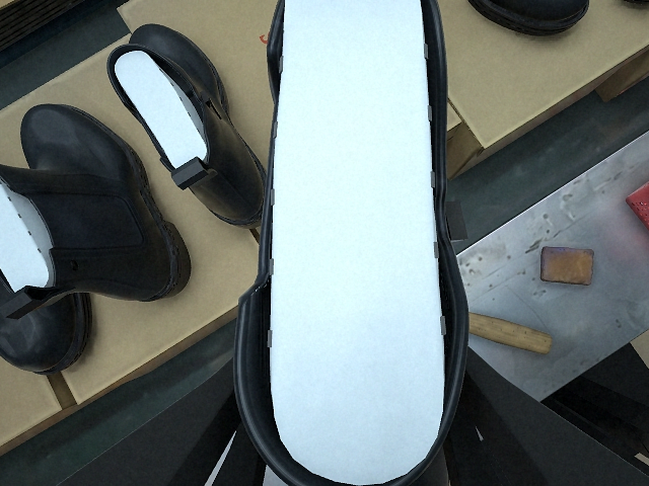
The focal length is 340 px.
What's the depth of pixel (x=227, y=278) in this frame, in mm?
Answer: Approximately 377 mm.
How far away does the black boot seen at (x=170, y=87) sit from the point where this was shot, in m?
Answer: Approximately 0.233 m.
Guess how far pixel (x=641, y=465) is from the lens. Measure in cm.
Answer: Approximately 48.5 cm.
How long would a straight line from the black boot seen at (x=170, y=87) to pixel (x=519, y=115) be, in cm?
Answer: Approximately 34.1 cm.
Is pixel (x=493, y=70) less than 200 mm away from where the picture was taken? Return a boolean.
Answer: False
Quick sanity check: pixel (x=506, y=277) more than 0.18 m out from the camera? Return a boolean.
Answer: True
